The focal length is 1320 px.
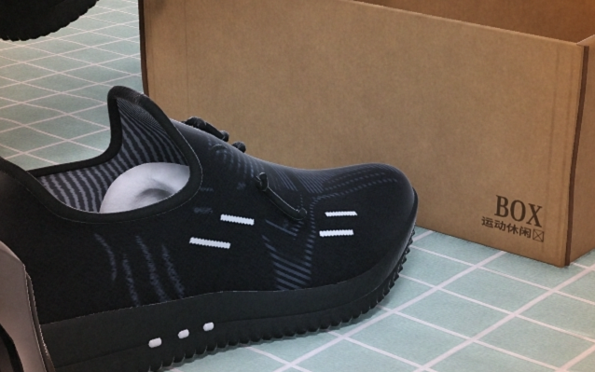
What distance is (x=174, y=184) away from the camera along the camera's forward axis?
614 millimetres

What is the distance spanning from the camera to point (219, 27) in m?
0.832

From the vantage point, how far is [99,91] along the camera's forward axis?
1.042 m

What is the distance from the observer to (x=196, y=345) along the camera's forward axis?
60.9cm

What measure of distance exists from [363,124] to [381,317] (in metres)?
0.158

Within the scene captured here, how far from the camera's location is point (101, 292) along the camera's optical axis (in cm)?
57.4

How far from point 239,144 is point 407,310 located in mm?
122

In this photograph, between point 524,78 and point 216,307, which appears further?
point 524,78

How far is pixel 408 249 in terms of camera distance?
2.272ft

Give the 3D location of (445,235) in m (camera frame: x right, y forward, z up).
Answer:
(0.086, 0.769, -0.029)

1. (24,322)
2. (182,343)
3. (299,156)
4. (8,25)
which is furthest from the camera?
(299,156)

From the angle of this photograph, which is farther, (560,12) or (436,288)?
(560,12)

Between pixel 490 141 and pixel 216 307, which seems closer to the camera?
pixel 216 307

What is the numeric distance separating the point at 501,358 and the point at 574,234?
0.128m

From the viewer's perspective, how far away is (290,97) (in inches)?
31.95

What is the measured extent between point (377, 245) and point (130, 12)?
0.727 m

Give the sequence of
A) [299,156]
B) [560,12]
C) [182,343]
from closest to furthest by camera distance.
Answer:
1. [182,343]
2. [299,156]
3. [560,12]

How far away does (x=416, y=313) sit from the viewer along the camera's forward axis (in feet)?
2.187

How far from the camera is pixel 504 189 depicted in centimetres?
73.4

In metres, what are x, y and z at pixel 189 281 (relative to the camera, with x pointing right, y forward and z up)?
(-0.049, 0.599, -0.043)

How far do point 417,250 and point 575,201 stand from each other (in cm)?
9.3

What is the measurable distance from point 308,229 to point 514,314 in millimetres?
118

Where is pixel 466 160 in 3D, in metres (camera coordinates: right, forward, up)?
(0.096, 0.744, 0.014)
